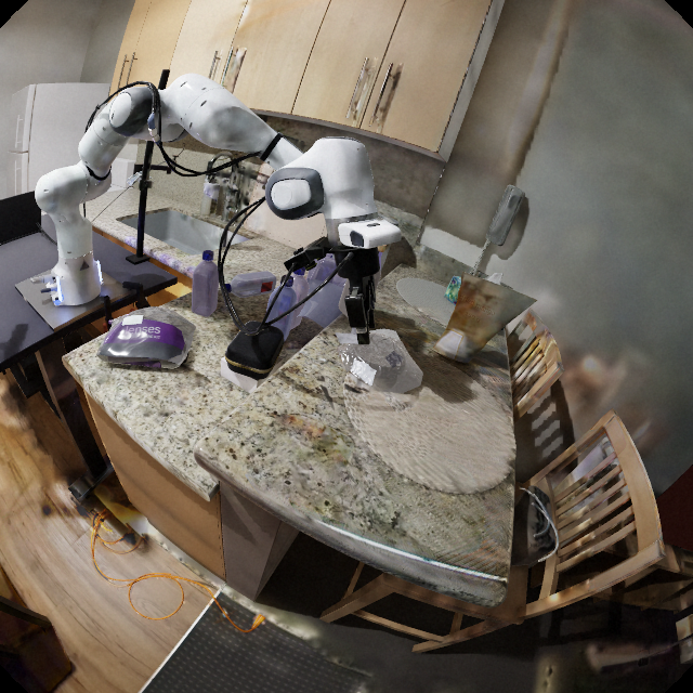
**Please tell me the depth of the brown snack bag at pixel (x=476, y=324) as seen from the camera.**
Roughly 74.8 centimeters.

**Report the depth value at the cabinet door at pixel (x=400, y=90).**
Somewhere near 79.2 centimeters.

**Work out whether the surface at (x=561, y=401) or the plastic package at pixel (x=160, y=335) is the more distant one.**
The surface at (x=561, y=401), I'd say.

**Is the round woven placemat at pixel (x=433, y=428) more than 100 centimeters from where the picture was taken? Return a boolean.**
False

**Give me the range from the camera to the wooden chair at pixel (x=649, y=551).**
I'd say 31.7 centimeters.

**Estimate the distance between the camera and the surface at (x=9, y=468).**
Roughly 83.8 centimeters from the viewpoint.

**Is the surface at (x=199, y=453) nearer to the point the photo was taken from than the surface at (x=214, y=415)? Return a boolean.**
True

